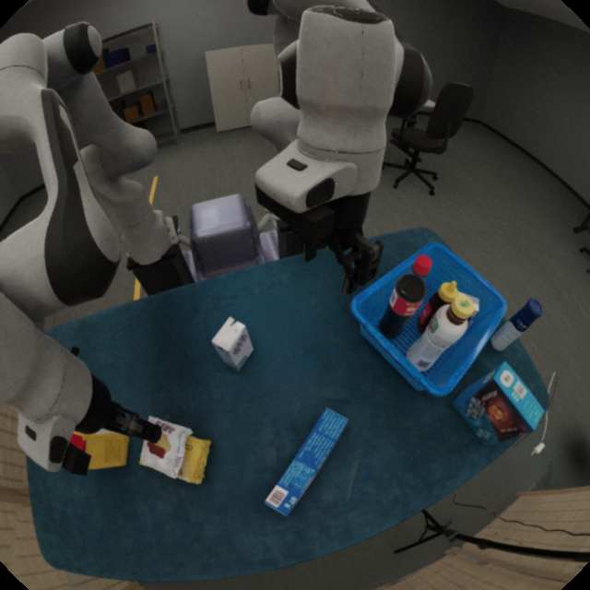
Question: Estimate how far from the lens the point at (102,433) is. [inches]
Answer: 15.2 inches

Question: How do the white carton located at (225,343) and the point at (47,130) compare, which is closer to the camera?
Answer: The point at (47,130)

Question: Report the depth value at the lamp stand located at (440,530). [inches]
Answer: 25.5 inches

Question: Measured from the camera, is the point at (295,489) farther than the spray can located at (507,336)?
Answer: No

Question: How far away does the cola bottle located at (408,294) sit from the point where this was shot? [inches]
Answer: 18.3 inches

